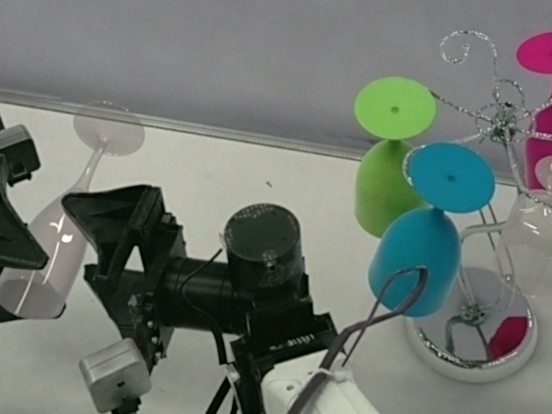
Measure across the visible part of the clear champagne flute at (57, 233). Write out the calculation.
Physical size ≈ 21.8 cm
Opposite edges: (17, 315), (120, 105)
Apparent size = √((120 − 17)² + (315 − 105)²) = 234 px
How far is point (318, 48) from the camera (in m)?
1.17
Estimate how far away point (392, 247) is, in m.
0.81
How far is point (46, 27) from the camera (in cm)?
125.3
